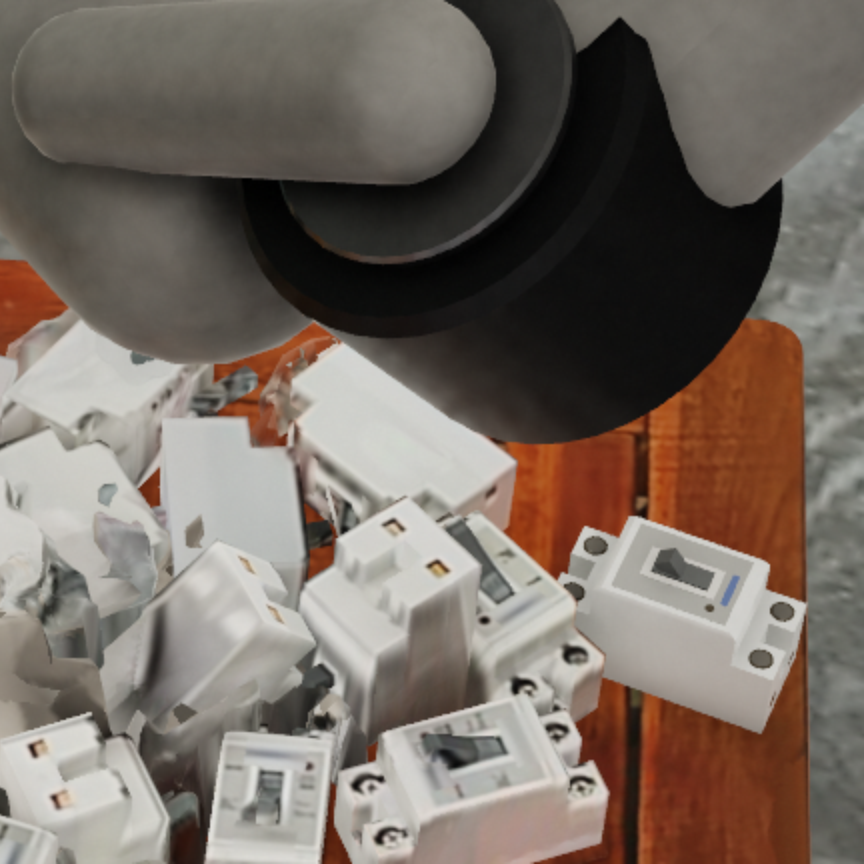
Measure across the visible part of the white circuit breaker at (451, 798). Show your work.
Real size ≈ 7.7 cm
Opposite edges: (338, 830), (593, 760)
Size in the image = sqrt((593 - 338)^2 + (830 - 760)^2) = 264 px
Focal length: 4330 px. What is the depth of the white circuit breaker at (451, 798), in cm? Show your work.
Depth = focal length * real size / size in the image = 4330 * 7.7 / 264 = 126.3 cm
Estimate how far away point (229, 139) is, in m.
0.807
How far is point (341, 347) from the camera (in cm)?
135.0
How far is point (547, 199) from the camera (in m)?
0.782
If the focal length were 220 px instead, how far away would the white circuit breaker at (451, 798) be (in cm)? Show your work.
Depth = focal length * real size / size in the image = 220 * 7.7 / 264 = 6.4 cm
